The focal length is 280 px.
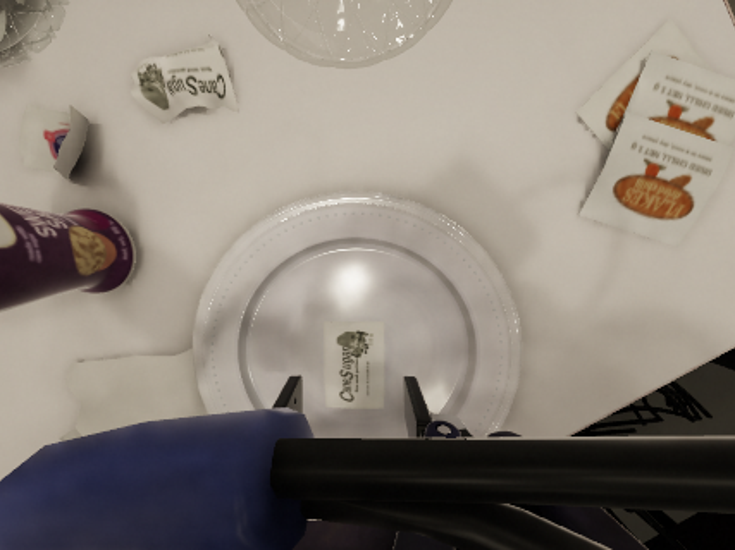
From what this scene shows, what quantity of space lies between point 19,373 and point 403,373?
0.793ft

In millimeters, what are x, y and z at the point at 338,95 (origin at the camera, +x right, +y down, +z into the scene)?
(-16, -99, 151)

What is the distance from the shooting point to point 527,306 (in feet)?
0.55

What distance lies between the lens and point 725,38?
14.6 cm

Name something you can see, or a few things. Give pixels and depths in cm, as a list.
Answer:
- small packet [665, 200]: 15.1 cm
- purple bottle [49, 260]: 11.7 cm
- cane sugar sachet [364, 375]: 16.7 cm

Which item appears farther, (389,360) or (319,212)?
(389,360)

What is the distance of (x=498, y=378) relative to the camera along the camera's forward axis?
16.1 centimetres

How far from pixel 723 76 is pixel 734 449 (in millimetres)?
233

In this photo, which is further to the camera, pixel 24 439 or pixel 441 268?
pixel 24 439

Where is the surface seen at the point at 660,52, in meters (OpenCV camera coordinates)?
(0.154, -0.117, 0.145)

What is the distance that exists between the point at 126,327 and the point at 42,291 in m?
0.06

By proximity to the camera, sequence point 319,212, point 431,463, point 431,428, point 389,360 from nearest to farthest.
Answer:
point 431,463
point 431,428
point 319,212
point 389,360

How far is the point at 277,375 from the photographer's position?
0.17m

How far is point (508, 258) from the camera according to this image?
0.16m

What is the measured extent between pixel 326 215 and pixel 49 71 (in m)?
0.17

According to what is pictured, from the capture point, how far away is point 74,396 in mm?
176

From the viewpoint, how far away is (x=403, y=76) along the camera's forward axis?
5.90 inches

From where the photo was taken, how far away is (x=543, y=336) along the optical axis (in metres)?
0.17
